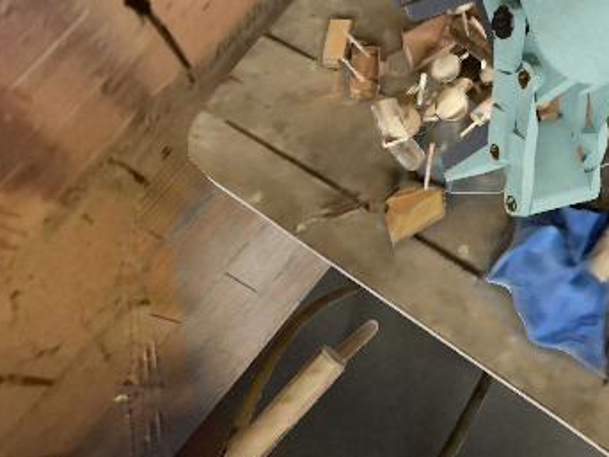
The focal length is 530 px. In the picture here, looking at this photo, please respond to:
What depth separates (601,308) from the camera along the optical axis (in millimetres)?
370

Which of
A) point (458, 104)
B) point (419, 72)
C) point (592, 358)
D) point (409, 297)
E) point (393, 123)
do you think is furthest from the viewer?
point (419, 72)

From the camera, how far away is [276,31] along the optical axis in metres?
0.531

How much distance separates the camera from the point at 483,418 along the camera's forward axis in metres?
1.148

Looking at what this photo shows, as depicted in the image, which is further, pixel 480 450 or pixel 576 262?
pixel 480 450

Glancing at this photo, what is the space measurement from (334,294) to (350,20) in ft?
2.505

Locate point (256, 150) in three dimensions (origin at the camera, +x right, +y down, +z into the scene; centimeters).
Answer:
(-4.4, -7.4, 49.2)

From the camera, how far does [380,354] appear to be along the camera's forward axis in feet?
4.083

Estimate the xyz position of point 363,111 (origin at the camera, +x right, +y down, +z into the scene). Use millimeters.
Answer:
(55, -109, 476)

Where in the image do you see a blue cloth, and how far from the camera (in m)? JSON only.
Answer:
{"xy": [558, 267], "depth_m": 0.372}

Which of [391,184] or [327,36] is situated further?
[327,36]

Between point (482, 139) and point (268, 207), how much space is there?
285 mm

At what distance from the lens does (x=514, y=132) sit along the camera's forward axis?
17.2 centimetres

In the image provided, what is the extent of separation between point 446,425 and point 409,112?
3.266 ft

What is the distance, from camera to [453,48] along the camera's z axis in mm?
466

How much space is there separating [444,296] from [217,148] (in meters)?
0.250

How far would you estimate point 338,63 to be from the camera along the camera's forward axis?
1.611 ft

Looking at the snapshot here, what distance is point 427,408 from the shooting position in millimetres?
1184
